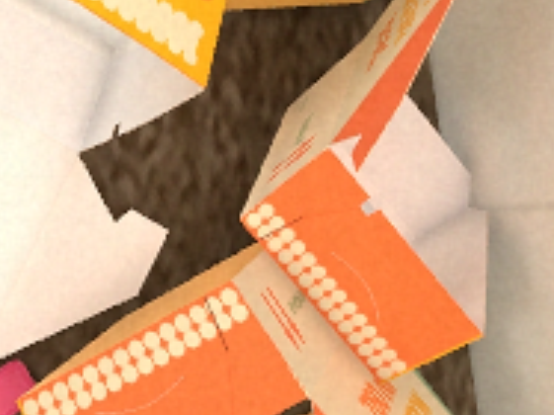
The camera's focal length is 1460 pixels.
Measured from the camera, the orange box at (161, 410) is 59.3 centimetres away.
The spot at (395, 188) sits 80.6 centimetres from the camera.
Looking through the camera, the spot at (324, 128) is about 66.3 centimetres away.
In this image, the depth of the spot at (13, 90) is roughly 66.4 centimetres.
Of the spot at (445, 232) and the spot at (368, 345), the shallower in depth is the spot at (368, 345).
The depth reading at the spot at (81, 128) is 67.7 centimetres.
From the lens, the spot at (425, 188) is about 80.5 centimetres away.
